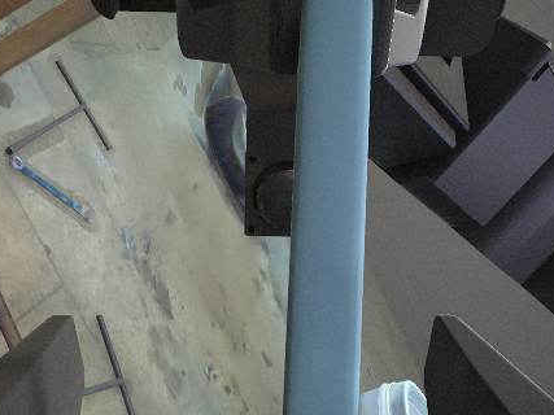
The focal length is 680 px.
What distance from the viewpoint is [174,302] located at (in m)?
1.14

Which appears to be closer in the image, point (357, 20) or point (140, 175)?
point (357, 20)

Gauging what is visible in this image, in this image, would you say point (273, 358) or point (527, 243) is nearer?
point (527, 243)

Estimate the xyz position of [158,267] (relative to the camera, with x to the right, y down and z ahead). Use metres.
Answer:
(-0.199, 0.102, 1.142)

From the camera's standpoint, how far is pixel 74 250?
2.991 ft

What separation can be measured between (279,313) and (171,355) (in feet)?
2.14

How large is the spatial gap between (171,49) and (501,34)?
4.882 ft

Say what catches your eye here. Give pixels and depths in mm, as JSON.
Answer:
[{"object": "wire basket", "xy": [7, 320], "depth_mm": 365}, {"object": "wooden stool", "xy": [3, 57], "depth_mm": 830}, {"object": "blue wrench", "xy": [83, 213], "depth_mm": 965}]

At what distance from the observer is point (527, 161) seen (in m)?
0.40

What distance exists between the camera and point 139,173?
1.23m

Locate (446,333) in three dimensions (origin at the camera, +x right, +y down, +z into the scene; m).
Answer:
(0.024, 0.018, 0.095)

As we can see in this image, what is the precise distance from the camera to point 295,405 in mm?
91

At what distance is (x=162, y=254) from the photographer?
1180mm

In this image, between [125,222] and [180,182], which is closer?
[125,222]

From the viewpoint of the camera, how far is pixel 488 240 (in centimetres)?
43.6

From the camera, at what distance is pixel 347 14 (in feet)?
0.26

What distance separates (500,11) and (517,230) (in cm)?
29.3

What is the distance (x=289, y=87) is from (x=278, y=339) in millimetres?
1425
